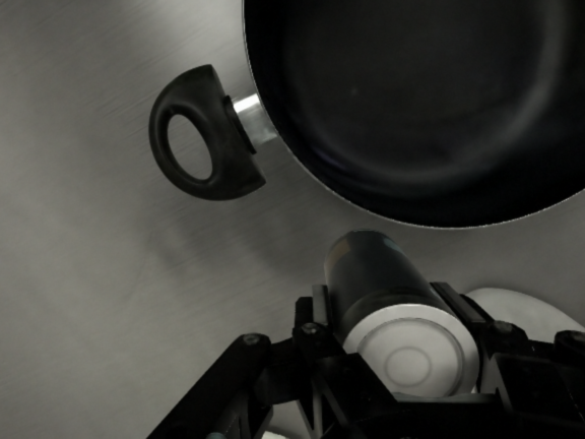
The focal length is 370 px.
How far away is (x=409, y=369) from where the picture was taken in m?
0.12

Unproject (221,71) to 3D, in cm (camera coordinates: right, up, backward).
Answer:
(-6.1, 12.5, -31.4)

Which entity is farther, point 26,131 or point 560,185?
point 26,131

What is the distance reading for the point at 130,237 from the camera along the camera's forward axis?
0.35 meters

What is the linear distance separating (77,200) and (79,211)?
11 mm

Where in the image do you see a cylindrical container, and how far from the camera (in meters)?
[365,262], 0.149 meters

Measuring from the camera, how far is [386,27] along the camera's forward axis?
0.987 feet

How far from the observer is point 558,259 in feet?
1.11

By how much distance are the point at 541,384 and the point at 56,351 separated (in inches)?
17.14

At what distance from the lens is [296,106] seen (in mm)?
313

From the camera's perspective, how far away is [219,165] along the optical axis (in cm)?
22.1

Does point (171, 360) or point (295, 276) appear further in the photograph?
point (171, 360)

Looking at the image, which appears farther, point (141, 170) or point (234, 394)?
point (141, 170)

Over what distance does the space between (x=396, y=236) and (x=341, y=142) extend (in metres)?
0.10

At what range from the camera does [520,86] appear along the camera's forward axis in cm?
30.7

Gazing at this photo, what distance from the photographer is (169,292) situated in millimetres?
360

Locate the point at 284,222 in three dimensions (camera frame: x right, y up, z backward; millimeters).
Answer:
(-8, -2, -341)

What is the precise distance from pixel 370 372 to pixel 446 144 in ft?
0.89
